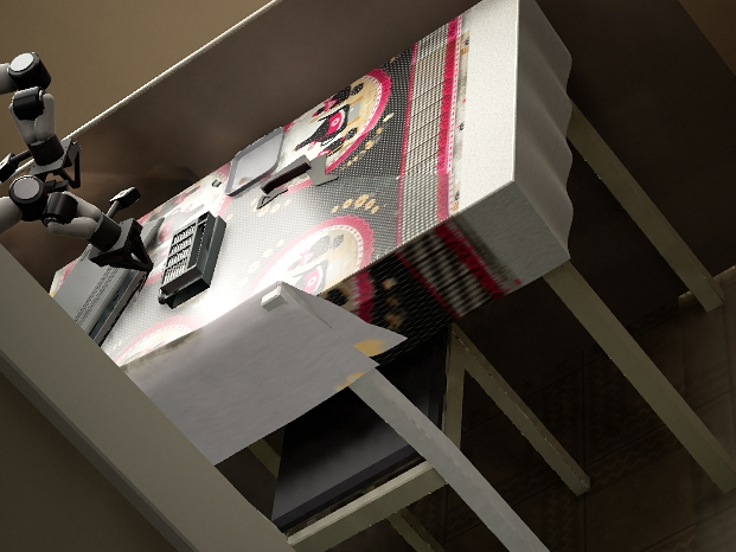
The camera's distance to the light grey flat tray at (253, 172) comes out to 15.0 feet.
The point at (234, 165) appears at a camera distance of 15.2 feet.
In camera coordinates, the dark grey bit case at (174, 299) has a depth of 14.3 feet.
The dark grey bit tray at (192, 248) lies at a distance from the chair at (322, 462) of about 1.5 feet.
